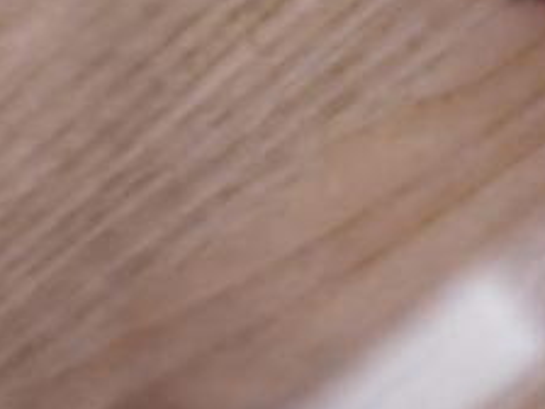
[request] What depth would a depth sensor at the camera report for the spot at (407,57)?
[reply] It's 9.4in away.
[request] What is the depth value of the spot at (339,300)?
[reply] Roughly 9.2in from the viewpoint.
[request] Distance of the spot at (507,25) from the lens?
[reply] Approximately 9.4in.
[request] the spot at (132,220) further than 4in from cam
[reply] yes
